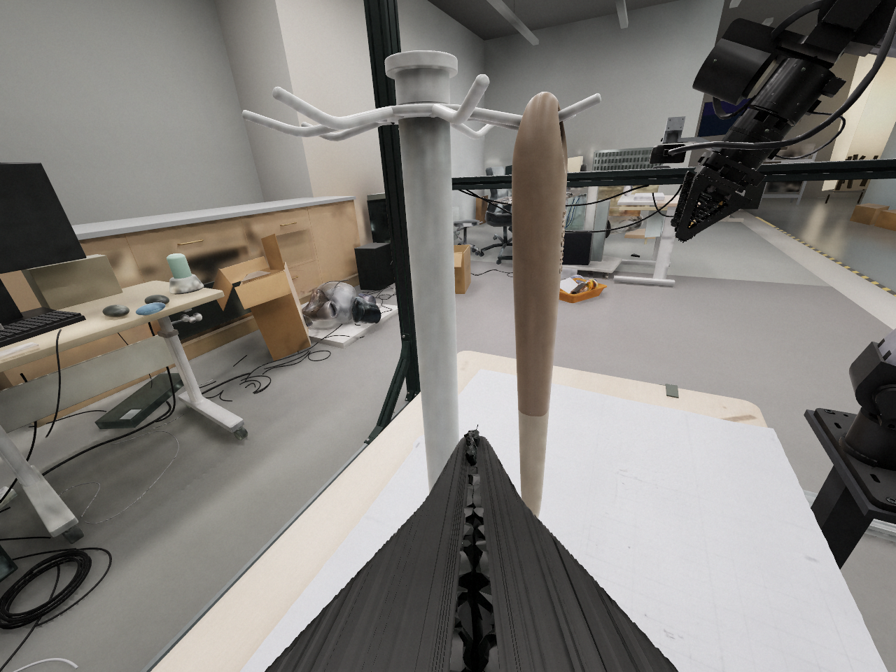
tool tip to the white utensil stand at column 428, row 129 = 10.7 centimetres.
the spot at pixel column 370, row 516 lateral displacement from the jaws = Left by 12.0 centimetres.
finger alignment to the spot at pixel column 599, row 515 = Right by 16.6 centimetres, down by 32.1 centimetres.
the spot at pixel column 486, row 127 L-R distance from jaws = Right by 0.3 centimetres.
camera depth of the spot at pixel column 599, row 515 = 44.0 centimetres.
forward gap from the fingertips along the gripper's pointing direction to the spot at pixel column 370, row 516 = 22.9 centimetres.
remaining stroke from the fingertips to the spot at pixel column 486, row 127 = 12.1 centimetres.
